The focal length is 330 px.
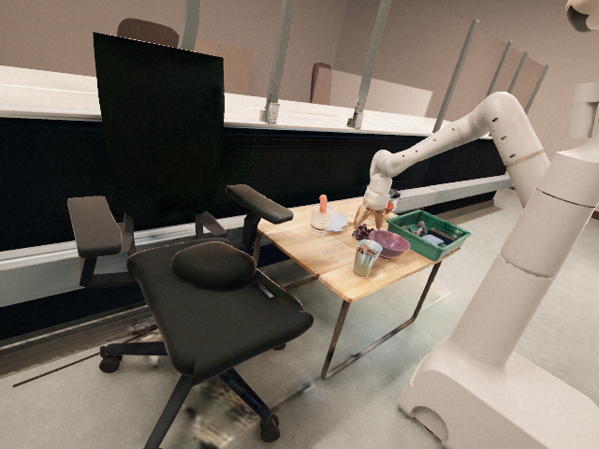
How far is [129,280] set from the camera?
0.978 m

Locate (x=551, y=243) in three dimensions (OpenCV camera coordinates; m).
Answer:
(0.676, 0.051, 0.896)

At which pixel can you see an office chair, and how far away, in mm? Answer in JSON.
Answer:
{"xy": [153, 115], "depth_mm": 998}

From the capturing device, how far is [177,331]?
765 millimetres

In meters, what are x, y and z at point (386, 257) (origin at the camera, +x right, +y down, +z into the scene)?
(0.330, 0.127, 1.276)

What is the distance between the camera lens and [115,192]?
3.162ft

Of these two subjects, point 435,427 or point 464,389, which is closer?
point 464,389

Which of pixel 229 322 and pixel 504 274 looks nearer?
pixel 229 322

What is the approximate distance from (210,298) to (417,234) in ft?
3.226

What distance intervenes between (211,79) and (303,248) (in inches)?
25.44

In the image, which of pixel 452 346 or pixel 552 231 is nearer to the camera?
pixel 552 231

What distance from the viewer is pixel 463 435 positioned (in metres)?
1.038

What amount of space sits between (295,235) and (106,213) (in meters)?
0.670

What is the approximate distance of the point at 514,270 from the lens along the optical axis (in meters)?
0.961

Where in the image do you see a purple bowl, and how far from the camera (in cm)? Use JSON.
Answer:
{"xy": [398, 247], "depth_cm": 132.7}

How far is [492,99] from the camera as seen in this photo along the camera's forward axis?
108.7 centimetres

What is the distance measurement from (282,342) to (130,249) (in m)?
0.582

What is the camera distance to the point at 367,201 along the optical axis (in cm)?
129.9

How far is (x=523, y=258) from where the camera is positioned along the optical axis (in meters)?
0.940
